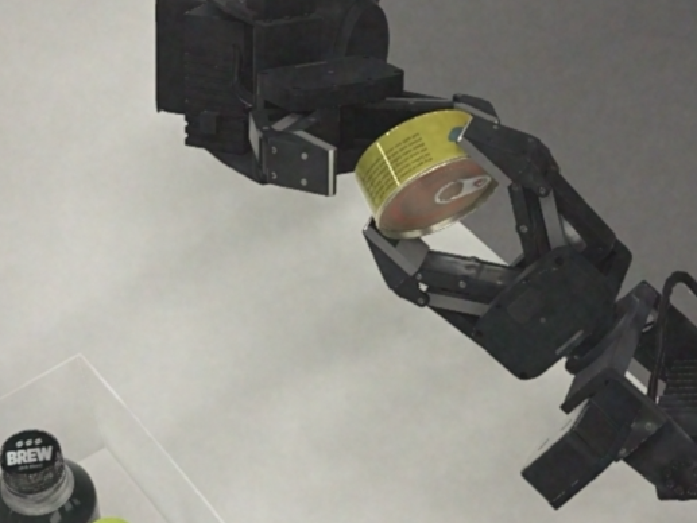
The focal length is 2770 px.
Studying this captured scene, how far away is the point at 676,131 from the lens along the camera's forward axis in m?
3.024

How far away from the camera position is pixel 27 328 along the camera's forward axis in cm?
184.7

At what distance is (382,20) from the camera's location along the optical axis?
1748 millimetres

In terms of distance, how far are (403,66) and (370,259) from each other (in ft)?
4.152

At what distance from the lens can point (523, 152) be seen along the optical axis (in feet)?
4.842

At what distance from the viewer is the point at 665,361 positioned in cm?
157.7

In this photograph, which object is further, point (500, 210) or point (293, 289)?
point (500, 210)

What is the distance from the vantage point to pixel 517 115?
3054mm

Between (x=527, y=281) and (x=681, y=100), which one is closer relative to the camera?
(x=527, y=281)

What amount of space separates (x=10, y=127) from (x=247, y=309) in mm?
249

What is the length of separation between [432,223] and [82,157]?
47.4 centimetres

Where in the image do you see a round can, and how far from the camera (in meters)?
[437,190], 1.508 meters

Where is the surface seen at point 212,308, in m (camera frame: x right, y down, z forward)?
(-0.091, 0.031, 1.848)

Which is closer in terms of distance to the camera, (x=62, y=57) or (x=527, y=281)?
(x=527, y=281)

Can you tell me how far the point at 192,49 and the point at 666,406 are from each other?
368 mm

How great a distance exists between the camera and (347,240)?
6.170 feet

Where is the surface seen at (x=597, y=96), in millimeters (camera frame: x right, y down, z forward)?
(276, -183, 3066)

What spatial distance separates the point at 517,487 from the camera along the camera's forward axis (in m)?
1.735
